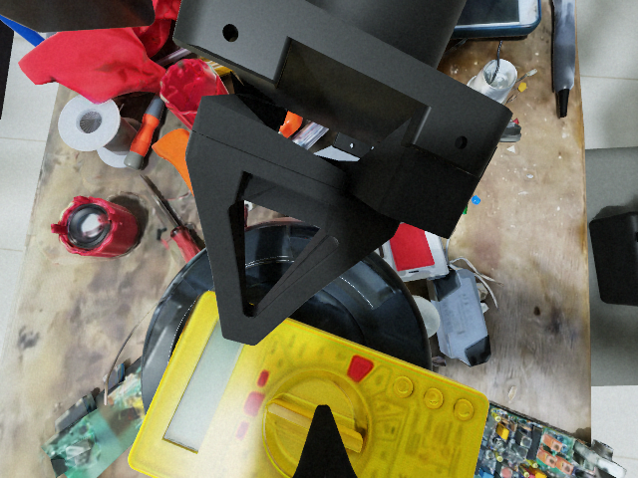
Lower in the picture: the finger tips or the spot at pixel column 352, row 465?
the spot at pixel column 352, row 465
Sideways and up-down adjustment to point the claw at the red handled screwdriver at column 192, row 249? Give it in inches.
left: 4.4 in, up: 0.3 in
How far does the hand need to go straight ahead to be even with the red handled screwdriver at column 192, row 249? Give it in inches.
about 6.1 in
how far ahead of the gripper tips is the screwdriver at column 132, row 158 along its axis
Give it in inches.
about 7.8 in
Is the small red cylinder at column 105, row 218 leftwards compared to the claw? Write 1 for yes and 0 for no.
1
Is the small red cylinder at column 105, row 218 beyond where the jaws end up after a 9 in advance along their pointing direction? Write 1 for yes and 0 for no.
0
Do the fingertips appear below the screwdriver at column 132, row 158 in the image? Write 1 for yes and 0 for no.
1
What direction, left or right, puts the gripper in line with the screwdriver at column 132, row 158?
left
